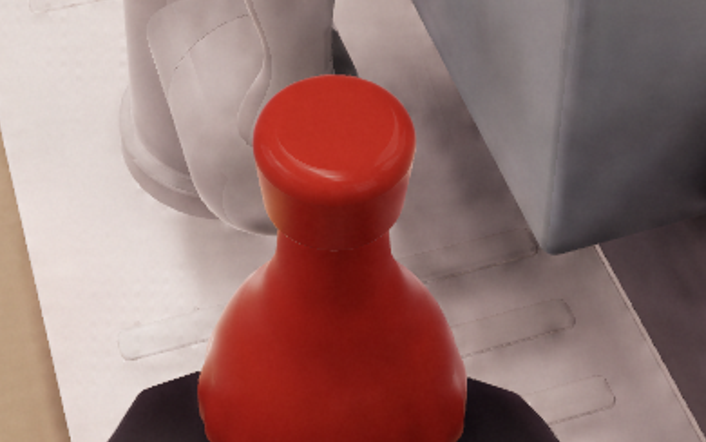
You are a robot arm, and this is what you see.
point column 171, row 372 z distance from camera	26.8 centimetres.
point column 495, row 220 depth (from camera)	29.2 centimetres.
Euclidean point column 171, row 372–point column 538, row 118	9.9 centimetres.
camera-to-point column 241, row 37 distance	24.0 centimetres.
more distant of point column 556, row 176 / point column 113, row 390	Point column 113, row 390.
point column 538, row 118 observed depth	20.5 centimetres.
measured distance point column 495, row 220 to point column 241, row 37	7.9 centimetres.
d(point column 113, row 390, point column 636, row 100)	12.1 centimetres.
